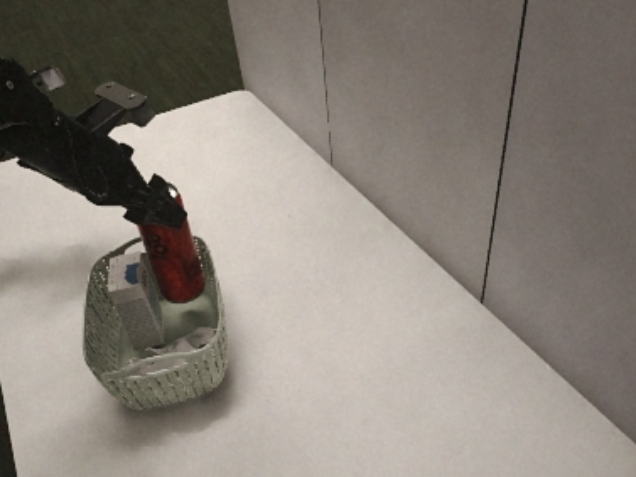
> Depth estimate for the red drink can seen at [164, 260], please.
70.3 cm.
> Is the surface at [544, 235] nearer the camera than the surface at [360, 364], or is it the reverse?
The surface at [544, 235].
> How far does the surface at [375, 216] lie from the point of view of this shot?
93.8 cm.
